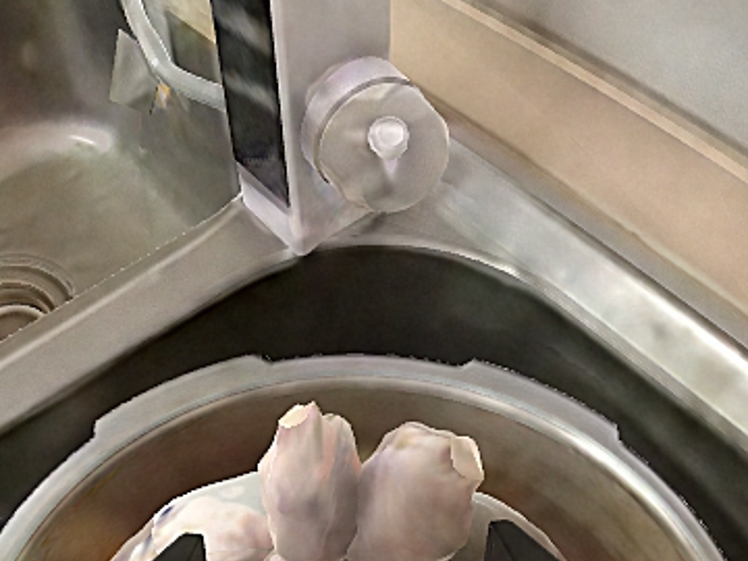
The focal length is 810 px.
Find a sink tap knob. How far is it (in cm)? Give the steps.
Pixel: (362, 140)
Edges: (322, 85), (430, 193)
Apparent size = √((430 - 322)² + (193 - 85)²) = 153 px
Real size ≈ 5.2 cm
Distance from the camera = focal length × real size / apparent size = 810 × 5.2 / 153 = 27.5 cm
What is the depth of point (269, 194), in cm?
31.2
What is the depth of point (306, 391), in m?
0.282
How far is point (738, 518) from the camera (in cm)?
26.2
